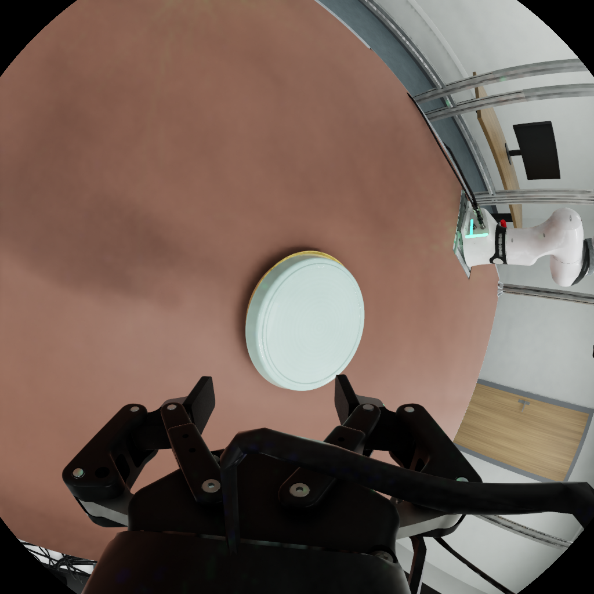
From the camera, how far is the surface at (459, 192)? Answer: Maybe 641 millimeters.
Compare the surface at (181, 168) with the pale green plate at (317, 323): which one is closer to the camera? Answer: The surface at (181, 168) is in front.
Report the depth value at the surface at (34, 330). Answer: 162 millimeters from the camera.
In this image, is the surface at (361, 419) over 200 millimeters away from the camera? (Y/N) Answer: N.
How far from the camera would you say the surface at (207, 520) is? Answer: It's 48 millimeters away.
